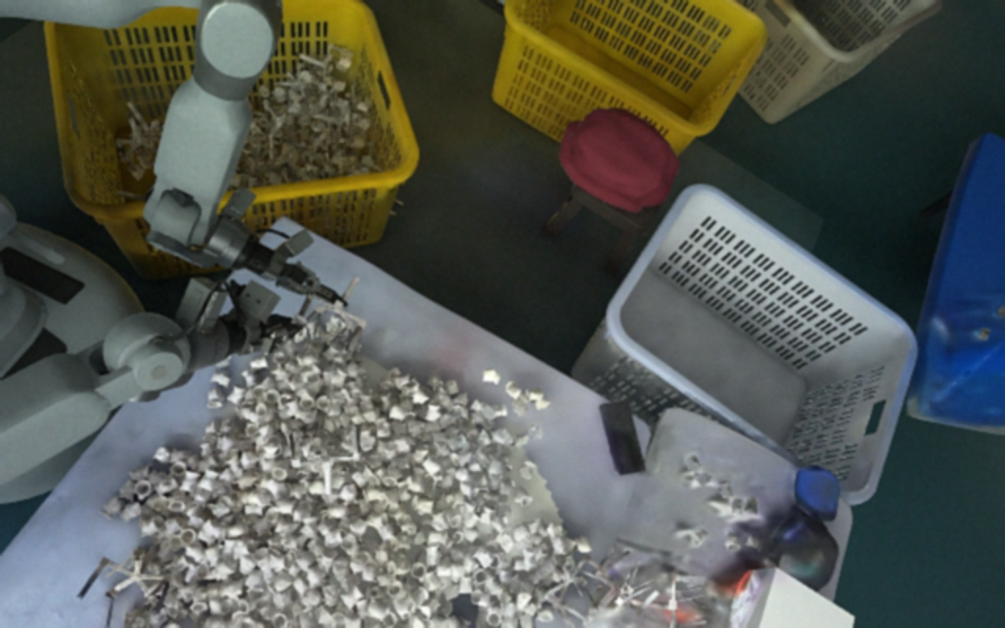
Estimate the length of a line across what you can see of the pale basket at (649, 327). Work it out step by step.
Physical span ~ 75.4 cm
Opposite edges: (626, 274), (890, 445)
Span in pixels = sqrt((890 - 626)**2 + (445 - 274)**2) = 315 px
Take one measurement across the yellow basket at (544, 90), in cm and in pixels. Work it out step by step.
Physical span ~ 75.7 cm
Opposite edges: (495, 78), (743, 78)
Span in pixels = 743 - 495 = 248 px
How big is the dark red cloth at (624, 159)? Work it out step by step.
Physical span ~ 33.6 cm
Opposite edges: (565, 130), (671, 183)
Span in pixels = sqrt((671 - 565)**2 + (183 - 130)**2) = 119 px
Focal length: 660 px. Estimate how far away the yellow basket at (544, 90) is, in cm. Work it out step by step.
Depth = focal length * physical span / span in pixels = 660 * 75.7 / 248 = 201.5 cm
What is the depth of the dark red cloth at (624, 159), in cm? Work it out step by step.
Depth = focal length * physical span / span in pixels = 660 * 33.6 / 119 = 186.4 cm
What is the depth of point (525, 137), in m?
2.21
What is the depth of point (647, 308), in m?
2.05
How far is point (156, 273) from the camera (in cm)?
167.9
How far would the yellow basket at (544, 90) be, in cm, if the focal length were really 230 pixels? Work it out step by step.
Depth = focal length * physical span / span in pixels = 230 * 75.7 / 248 = 70.2 cm
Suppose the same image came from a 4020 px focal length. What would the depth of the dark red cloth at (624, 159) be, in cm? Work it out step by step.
Depth = focal length * physical span / span in pixels = 4020 * 33.6 / 119 = 1135.1 cm
